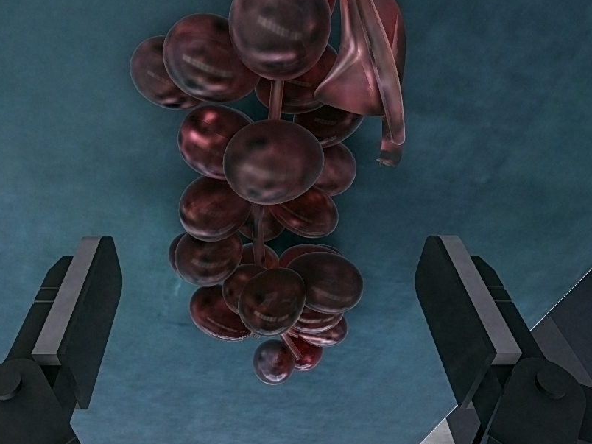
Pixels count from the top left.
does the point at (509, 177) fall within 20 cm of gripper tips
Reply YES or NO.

YES

